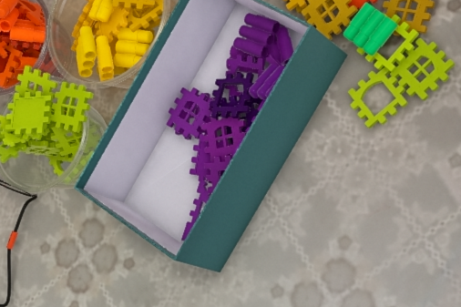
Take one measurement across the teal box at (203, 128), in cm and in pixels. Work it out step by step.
Physical size ≈ 29.3 cm
Edge pixels: (141, 236), (275, 7)
Size in the image = √((275 - 141)² + (236 - 7)²) = 265 px
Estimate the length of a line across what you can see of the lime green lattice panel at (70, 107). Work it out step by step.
Physical size ≈ 5.3 cm
Edge pixels: (65, 129), (76, 85)
Size in the image = √((76 - 65)² + (129 - 85)²) = 45 px
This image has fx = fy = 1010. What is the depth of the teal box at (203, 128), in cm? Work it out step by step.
Distance = focal length · physical size / size in the image = 1010 · 29.3 / 265 = 111.7 cm
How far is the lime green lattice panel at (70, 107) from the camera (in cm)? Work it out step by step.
Distance = focal length · physical size / size in the image = 1010 · 5.3 / 45 = 119.0 cm
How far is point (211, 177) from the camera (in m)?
1.142
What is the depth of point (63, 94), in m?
1.184
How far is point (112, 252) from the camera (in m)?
1.218
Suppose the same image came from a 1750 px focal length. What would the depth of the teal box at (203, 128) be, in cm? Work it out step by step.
Distance = focal length · physical size / size in the image = 1750 · 29.3 / 265 = 193.5 cm
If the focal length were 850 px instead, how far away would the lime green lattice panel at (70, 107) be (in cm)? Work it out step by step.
Distance = focal length · physical size / size in the image = 850 · 5.3 / 45 = 100.1 cm
